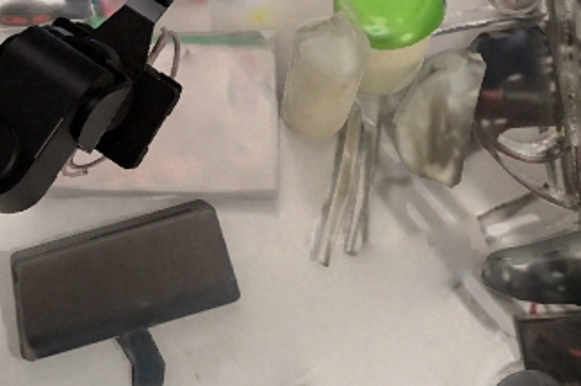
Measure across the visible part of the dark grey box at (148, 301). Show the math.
Real size ≈ 17.1 cm
Edges: (17, 338), (235, 277)
Size in the image = √((235 - 17)² + (338 - 277)²) = 226 px
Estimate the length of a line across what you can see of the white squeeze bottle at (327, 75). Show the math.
Real size ≈ 5.9 cm
Edges: (288, 68), (359, 81)
Size in the image = √((359 - 288)² + (81 - 68)²) = 72 px
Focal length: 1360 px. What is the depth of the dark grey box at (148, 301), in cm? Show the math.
Distance from the camera = focal length · real size / size in the image = 1360 · 17.1 / 226 = 102.9 cm
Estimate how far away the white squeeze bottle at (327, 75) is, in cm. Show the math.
Distance from the camera = focal length · real size / size in the image = 1360 · 5.9 / 72 = 111.4 cm
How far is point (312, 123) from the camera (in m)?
1.099
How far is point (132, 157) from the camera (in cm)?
92.9
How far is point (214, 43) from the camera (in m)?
1.141
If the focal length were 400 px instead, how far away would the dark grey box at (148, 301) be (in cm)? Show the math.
Distance from the camera = focal length · real size / size in the image = 400 · 17.1 / 226 = 30.3 cm
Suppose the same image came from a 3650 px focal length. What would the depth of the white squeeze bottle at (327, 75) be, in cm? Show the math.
Distance from the camera = focal length · real size / size in the image = 3650 · 5.9 / 72 = 299.1 cm
